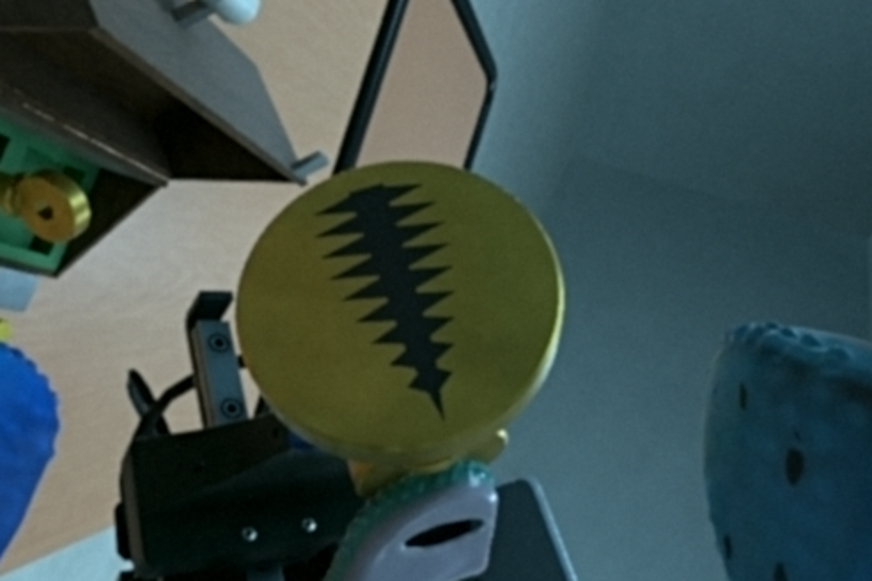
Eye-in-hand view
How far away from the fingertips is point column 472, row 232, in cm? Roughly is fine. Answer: 3 centimetres
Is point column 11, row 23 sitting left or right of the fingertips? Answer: left
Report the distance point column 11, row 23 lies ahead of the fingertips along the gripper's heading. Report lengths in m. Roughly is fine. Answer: 0.17 metres
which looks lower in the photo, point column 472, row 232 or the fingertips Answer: the fingertips
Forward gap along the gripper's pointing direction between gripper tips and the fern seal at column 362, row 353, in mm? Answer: 12 millimetres
